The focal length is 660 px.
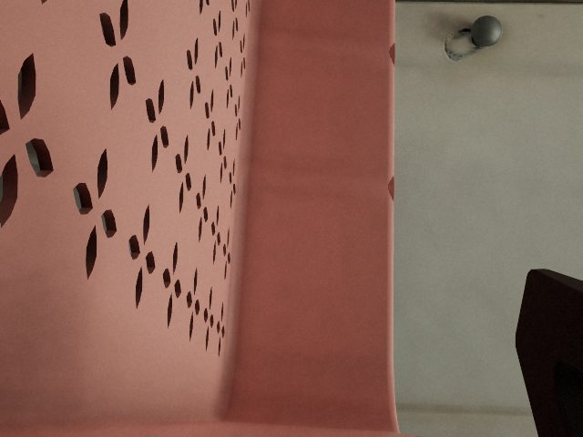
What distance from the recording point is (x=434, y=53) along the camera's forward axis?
2.385ft

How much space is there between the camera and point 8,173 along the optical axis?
8.1cm

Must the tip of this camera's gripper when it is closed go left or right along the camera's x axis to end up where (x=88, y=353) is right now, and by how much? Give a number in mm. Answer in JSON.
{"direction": "left", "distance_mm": 32}

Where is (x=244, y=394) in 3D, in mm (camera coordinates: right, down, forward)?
(-19, 70, 263)

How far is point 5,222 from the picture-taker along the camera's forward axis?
7.9 centimetres

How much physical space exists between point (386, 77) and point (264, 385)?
0.513ft

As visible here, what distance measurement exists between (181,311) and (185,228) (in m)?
0.023

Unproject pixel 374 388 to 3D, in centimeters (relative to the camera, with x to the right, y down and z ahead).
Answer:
(3.4, 7.0, 27.1)

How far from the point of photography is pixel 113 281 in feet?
0.397

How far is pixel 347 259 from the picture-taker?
0.291m

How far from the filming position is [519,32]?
72.0cm

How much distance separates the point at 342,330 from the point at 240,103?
0.109 meters

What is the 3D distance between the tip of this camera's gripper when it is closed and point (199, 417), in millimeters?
121

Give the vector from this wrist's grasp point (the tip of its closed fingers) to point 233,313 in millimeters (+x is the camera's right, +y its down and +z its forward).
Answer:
(-23, 27, 176)

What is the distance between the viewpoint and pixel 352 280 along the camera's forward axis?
0.288 metres

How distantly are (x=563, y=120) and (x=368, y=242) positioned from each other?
0.522 m

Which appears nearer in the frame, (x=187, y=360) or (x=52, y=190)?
(x=52, y=190)

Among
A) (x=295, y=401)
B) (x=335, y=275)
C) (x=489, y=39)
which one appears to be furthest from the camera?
(x=489, y=39)

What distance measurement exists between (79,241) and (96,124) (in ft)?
0.066

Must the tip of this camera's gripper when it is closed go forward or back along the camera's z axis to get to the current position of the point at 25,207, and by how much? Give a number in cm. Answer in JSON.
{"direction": "back", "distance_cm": 1.9}

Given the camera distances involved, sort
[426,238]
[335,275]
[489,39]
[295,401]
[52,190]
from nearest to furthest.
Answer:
[52,190]
[295,401]
[335,275]
[489,39]
[426,238]

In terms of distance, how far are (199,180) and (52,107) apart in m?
0.111

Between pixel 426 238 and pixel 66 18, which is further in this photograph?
pixel 426 238

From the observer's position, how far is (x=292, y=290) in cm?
28.4

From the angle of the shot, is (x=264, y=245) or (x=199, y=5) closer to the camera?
(x=199, y=5)

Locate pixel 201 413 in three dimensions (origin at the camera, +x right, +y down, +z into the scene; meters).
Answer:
(-0.030, 0.065, 0.219)

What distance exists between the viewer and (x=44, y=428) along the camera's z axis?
82 millimetres
